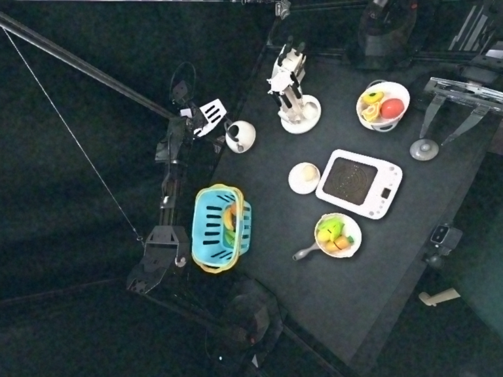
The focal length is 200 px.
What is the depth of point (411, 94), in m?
0.537
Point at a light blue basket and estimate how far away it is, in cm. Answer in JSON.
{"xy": [202, 202], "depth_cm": 71.4}
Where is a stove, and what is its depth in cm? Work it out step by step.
Pixel: (376, 186)
Opposite edges: (348, 209), (370, 157)
Size in pixels = sqrt((370 - 348)^2 + (209 - 157)^2) = 56 px
True size ≈ 15.5 cm
Depth = focal length * true size / size in pixels = 200 * 15.5 / 56 = 55.4 cm
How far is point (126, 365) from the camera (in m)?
0.508
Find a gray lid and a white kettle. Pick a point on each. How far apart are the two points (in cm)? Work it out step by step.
Gray lid: at (418, 148), depth ≈ 50.7 cm
White kettle: at (239, 135), depth ≈ 73.6 cm
Difference in the image plane ≈ 47.7 cm
Depth difference = 73.6 - 50.7 = 22.9 cm
Distance = sqrt(difference in the image plane^2 + depth difference^2) = sqrt(47.7^2 + 22.9^2) = 52.9 cm
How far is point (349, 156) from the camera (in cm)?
56.7
